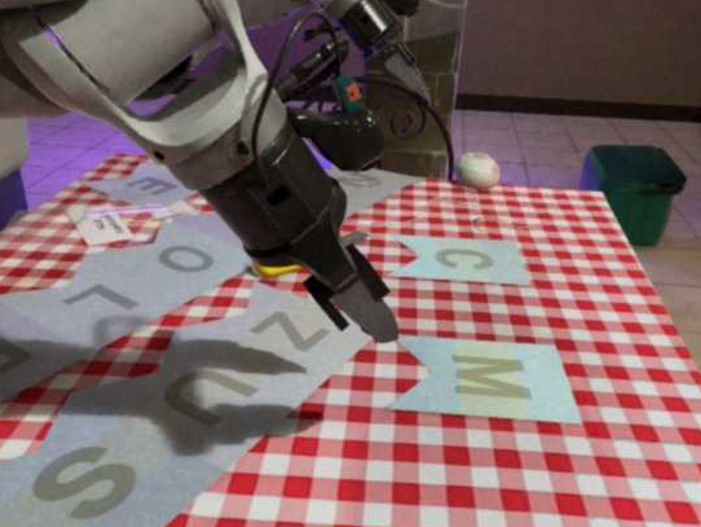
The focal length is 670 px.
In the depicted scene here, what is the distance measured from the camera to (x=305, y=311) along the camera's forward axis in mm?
658

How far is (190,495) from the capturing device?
17.40 inches

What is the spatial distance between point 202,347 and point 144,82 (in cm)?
30.6

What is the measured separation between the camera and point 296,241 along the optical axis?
1.295 feet

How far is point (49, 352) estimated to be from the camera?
58.1 cm

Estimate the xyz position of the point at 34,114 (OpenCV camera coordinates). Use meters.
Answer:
(-0.177, -0.083, 0.379)

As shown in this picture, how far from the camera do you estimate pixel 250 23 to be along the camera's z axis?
1.049 metres

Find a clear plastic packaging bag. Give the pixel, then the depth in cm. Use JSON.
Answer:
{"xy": [66, 218], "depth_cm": 83.5}

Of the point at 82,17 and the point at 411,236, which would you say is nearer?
the point at 82,17

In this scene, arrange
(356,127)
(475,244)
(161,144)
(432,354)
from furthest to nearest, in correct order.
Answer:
(475,244) > (432,354) > (356,127) > (161,144)

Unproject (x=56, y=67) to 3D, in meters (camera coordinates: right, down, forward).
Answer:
(-0.134, -0.089, 0.310)

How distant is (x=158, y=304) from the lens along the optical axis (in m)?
0.659

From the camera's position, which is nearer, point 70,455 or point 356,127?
point 356,127

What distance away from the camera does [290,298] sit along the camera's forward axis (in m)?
0.680

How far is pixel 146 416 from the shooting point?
511 millimetres

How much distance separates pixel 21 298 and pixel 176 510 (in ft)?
1.107

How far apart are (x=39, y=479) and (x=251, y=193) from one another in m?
0.253

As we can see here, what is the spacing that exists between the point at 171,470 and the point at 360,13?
27.67 inches
